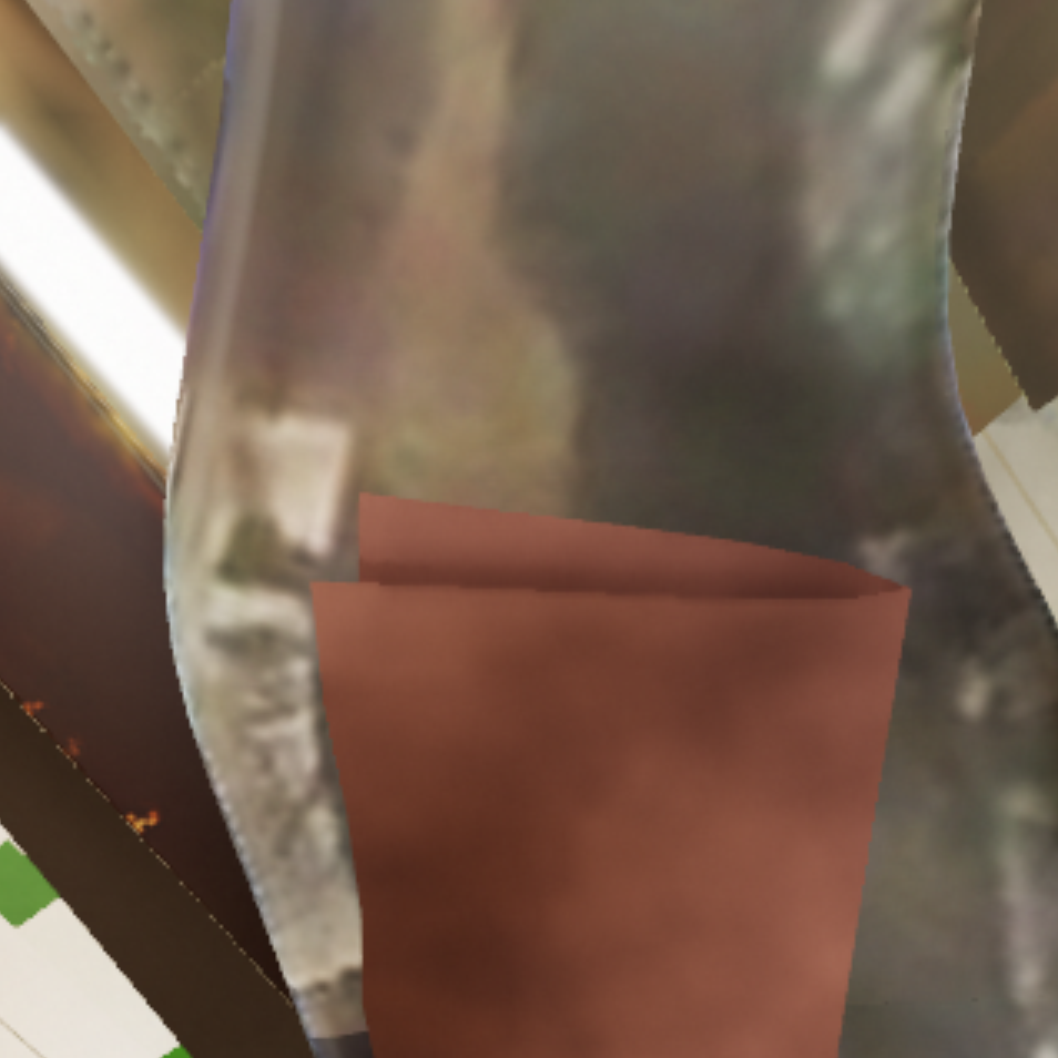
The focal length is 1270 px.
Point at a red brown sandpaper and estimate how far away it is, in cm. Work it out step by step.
Pixel: (573, 1029)
Edges: (359, 910), (847, 980)
Apparent size = sqrt((847 - 359)^2 + (980 - 910)^2) = 493 px
Physical size ≈ 3.1 cm
Distance from the camera = focal length * physical size / apparent size = 1270 * 3.1 / 493 = 8.0 cm
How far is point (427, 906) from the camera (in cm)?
7.9
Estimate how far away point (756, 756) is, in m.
0.07
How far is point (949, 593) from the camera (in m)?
0.10
